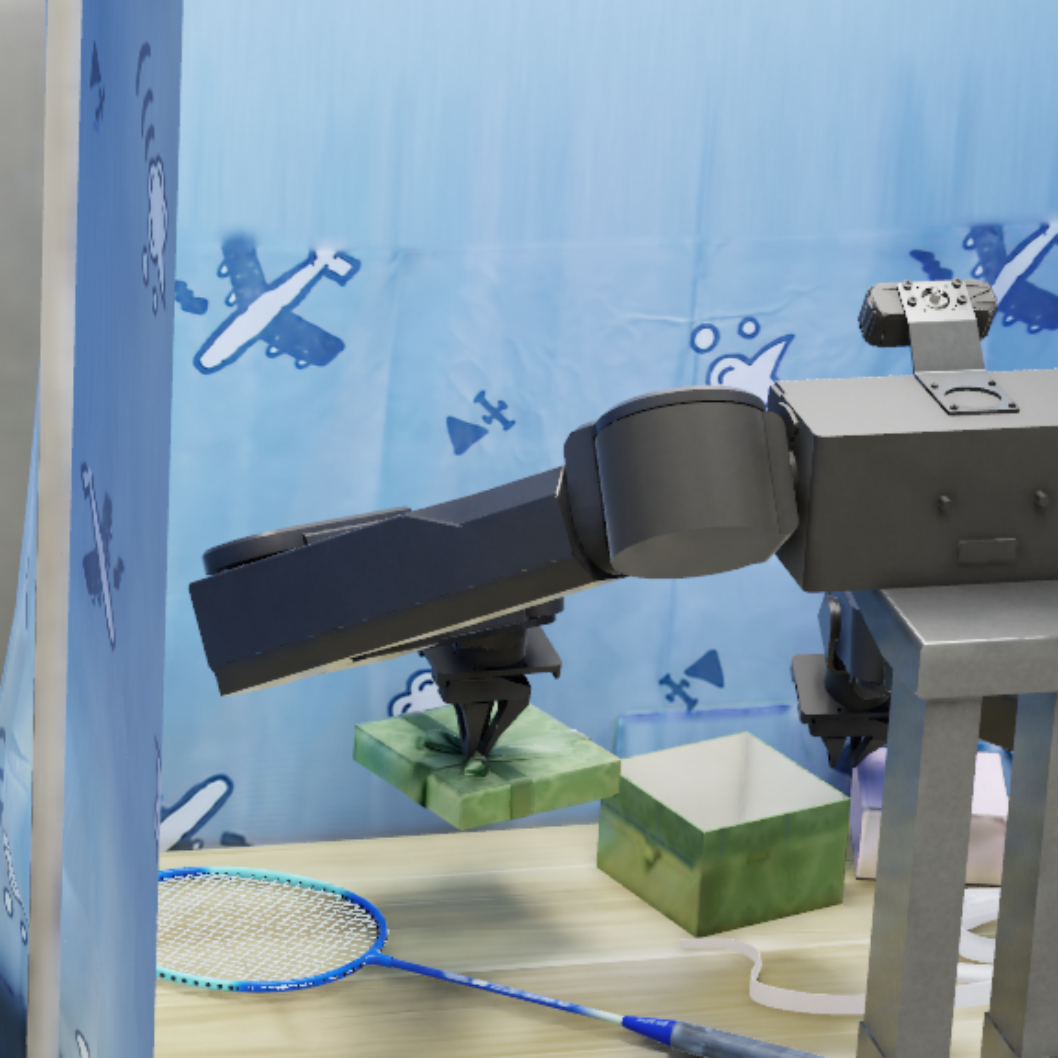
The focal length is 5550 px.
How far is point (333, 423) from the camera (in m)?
4.472
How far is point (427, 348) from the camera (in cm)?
447.4
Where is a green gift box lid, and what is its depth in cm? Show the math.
Position in the image: (471, 792)
Edge pixels: (386, 780), (591, 741)
Apparent span = √((591 − 386)² + (780 − 741)²) = 209 px
Physical span ≈ 16.7 cm
Depth = focal length × physical span ÷ apparent span = 5550 × 16.7 ÷ 209 = 443.5 cm
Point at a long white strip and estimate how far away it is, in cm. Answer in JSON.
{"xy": [807, 1000], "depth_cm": 434.7}
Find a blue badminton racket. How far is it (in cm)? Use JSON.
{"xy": [722, 1047], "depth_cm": 425.1}
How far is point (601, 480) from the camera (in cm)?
384.2
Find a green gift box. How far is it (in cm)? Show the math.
Position in the image: (667, 827)
Edge pixels: (597, 862), (850, 806)
Apparent span = √((850 − 597)² + (862 − 806)²) = 259 px
Physical span ≈ 21.9 cm
Depth = focal length × physical span ÷ apparent span = 5550 × 21.9 ÷ 259 = 469.3 cm
